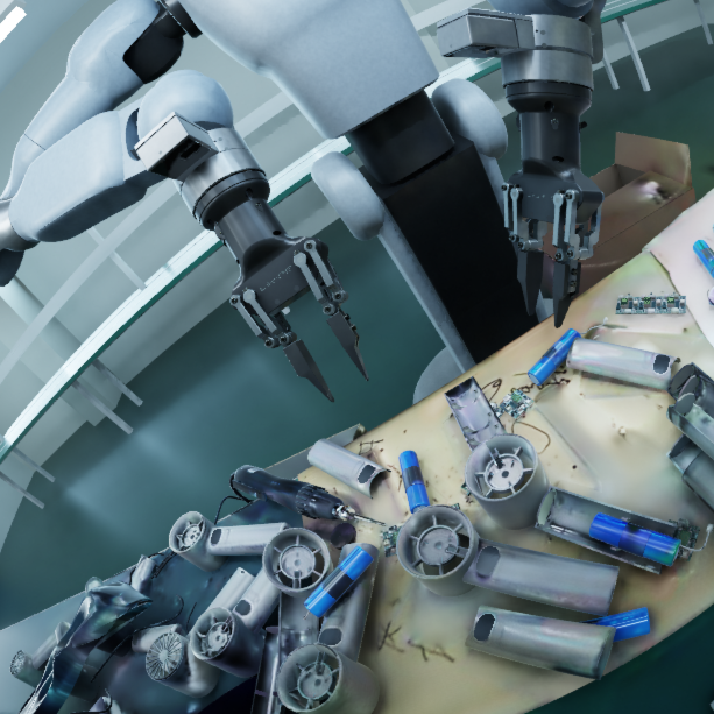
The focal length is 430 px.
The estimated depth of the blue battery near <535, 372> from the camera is 37 centimeters.
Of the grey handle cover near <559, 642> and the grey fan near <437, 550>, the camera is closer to the grey handle cover.
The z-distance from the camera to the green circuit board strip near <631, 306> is 36 centimeters.
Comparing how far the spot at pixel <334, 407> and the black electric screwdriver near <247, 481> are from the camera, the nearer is the black electric screwdriver near <247, 481>.
